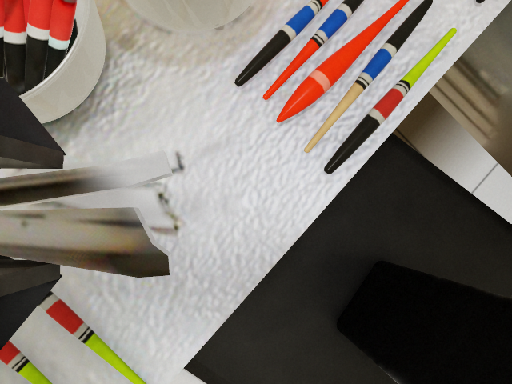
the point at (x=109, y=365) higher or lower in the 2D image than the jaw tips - lower
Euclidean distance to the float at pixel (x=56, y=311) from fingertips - 3.9 in
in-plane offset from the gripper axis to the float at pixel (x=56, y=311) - 1.2 in left, then 2.1 in down
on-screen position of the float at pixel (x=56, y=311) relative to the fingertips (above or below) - below
